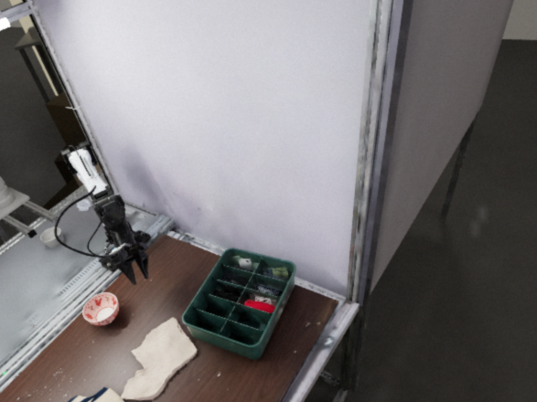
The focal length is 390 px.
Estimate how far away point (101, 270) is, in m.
1.395
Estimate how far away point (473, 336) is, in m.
1.746
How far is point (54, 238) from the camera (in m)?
1.502
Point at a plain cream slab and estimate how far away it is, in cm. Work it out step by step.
Position in the image: (155, 358)
Edges: (120, 396), (184, 333)
Size in the image = sqrt((184 - 120)**2 + (396 - 333)**2) = 90 px
Real size ~ 24.2 cm
Distance from the camera = focal length * real size / size in the image = 390 * 24.2 / 90 = 104.9 cm
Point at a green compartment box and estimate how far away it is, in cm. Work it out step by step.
Position in the image: (211, 319)
Edges: (204, 281), (279, 317)
Size in the image = sqrt((279 - 204)**2 + (317 - 281)**2) = 83 px
Real size ~ 24.3 cm
Distance from the camera = focal length * real size / size in the image = 390 * 24.3 / 83 = 114.2 cm
